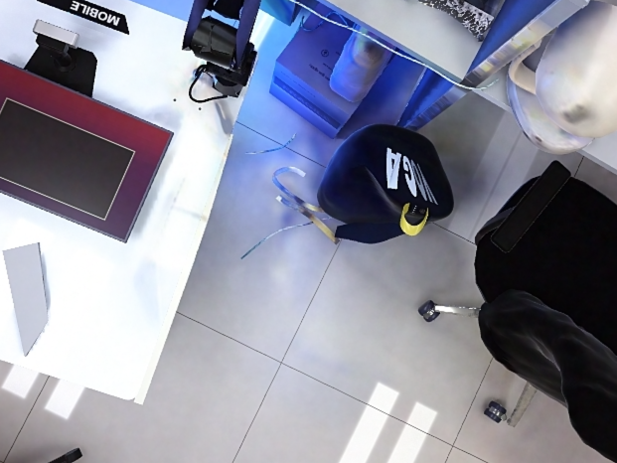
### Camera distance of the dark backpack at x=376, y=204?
6.1 feet

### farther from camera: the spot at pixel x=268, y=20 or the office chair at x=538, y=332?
the spot at pixel x=268, y=20

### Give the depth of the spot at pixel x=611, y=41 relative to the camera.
3.6 feet

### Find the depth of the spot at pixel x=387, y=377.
6.9 feet

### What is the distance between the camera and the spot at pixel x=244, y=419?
6.7 feet

